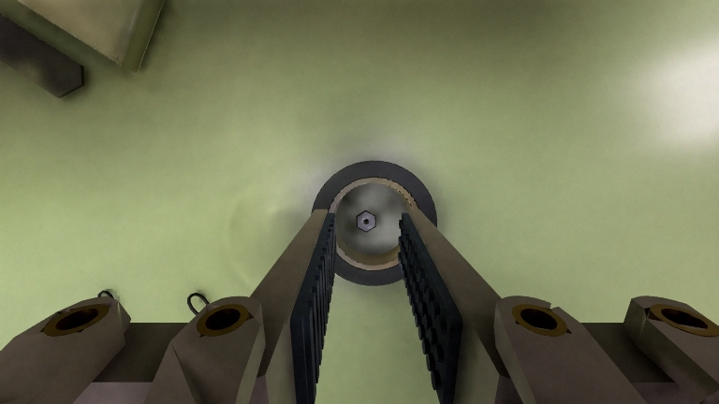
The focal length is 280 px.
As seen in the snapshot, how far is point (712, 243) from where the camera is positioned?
5.76 inches

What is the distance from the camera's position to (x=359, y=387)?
0.501 feet

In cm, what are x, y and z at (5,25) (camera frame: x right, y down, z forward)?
(-17.2, -8.5, 13.7)

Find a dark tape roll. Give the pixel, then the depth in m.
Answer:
(410, 194), 0.127 m

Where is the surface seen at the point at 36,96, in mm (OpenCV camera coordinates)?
(-162, -53, 142)

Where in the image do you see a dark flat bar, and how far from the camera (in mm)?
(36,51), 138 mm

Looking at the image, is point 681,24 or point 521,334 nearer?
point 521,334

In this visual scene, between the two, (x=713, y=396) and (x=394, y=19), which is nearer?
(x=713, y=396)

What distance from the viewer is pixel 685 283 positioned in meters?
0.15

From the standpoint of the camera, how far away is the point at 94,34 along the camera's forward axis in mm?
127

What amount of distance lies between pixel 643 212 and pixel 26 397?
213 millimetres

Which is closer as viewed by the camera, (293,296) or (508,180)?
(293,296)

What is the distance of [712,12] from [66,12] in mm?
304

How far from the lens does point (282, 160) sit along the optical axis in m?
0.14

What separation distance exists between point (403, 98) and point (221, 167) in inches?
3.89

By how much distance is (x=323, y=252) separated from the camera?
2.64 inches

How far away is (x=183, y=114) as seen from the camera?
0.467ft

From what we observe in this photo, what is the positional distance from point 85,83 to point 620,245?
0.932 ft

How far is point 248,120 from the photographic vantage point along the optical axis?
142 mm
